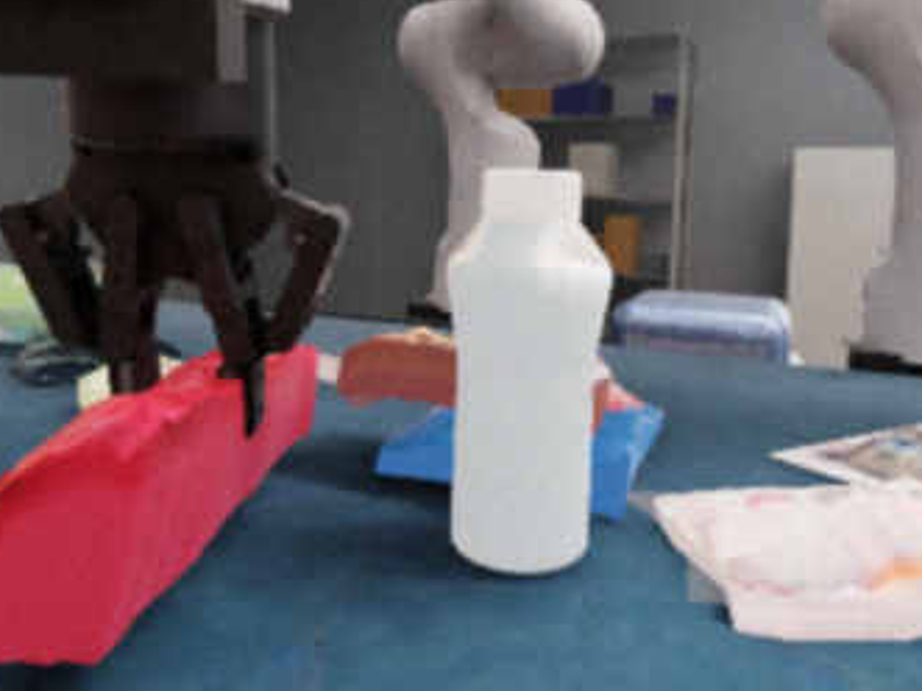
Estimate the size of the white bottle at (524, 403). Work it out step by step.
Physical span ≈ 13.9 cm
Edges: (519, 573), (531, 220)
Apparent span = sqrt((531 - 519)^2 + (573 - 220)^2) = 353 px
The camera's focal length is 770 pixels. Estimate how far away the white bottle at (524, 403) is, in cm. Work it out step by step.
Distance from the camera = focal length * physical span / apparent span = 770 * 13.9 / 353 = 30.3 cm
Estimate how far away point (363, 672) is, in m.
0.240
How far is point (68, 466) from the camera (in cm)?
22.8
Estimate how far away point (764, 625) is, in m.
0.269
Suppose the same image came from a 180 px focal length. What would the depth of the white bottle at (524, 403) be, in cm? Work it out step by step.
Distance from the camera = focal length * physical span / apparent span = 180 * 13.9 / 353 = 7.1 cm
